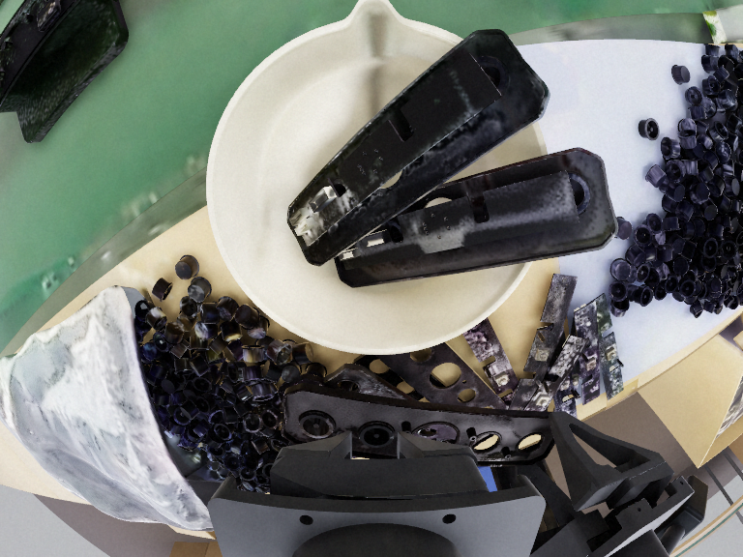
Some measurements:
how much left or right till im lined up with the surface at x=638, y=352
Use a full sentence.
In the left-right direction, the surface at x=638, y=352 is displaced from the claw by 31.1 centimetres right.
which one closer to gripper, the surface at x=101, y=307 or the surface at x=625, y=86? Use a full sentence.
Between the surface at x=101, y=307 and the surface at x=625, y=86, my fingertips are closest to the surface at x=101, y=307.
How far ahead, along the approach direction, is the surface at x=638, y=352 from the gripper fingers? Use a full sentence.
For the fingertips to be even with the surface at x=638, y=352, the arm must advance 12.3 centimetres.
